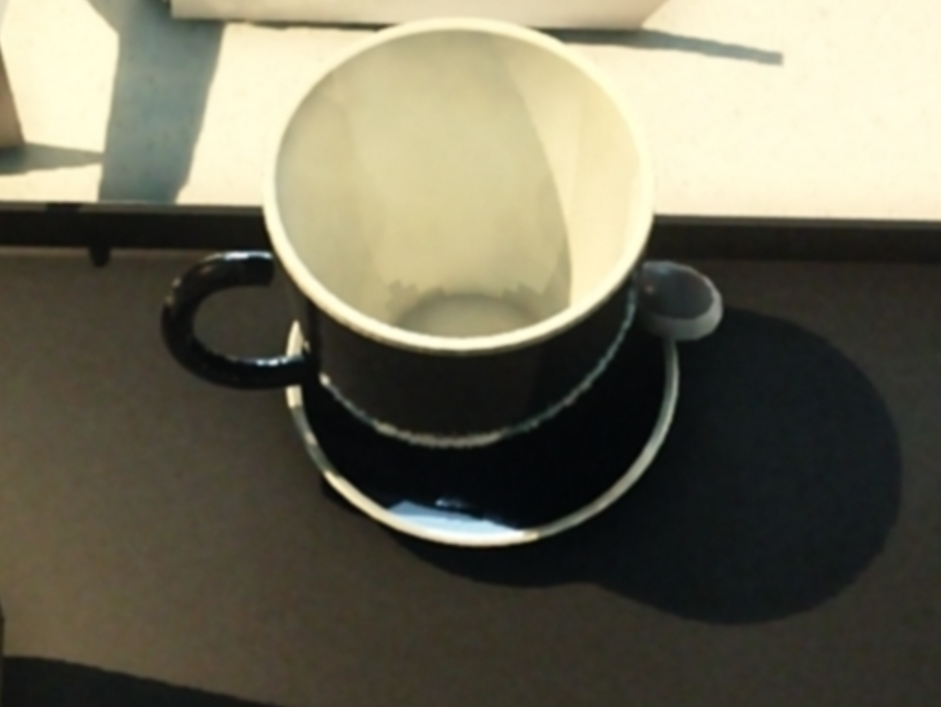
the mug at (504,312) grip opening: 3.3 in
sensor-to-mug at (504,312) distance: 22.3 in
